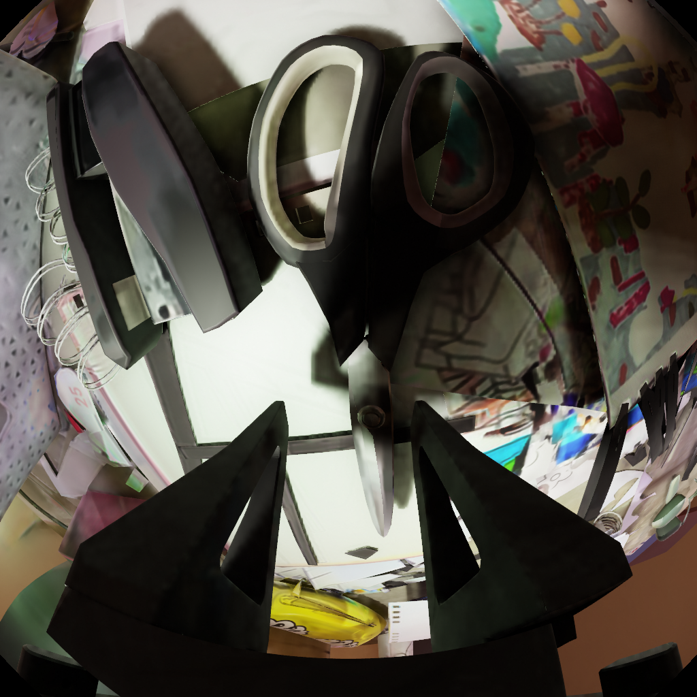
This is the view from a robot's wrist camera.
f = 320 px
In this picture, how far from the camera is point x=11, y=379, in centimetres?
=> 9.7 centimetres
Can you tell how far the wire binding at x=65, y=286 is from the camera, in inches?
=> 3.6 inches
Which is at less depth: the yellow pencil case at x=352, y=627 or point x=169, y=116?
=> point x=169, y=116
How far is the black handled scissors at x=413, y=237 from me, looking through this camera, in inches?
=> 3.1 inches
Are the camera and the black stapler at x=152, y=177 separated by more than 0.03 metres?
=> yes
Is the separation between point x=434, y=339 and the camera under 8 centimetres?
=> no
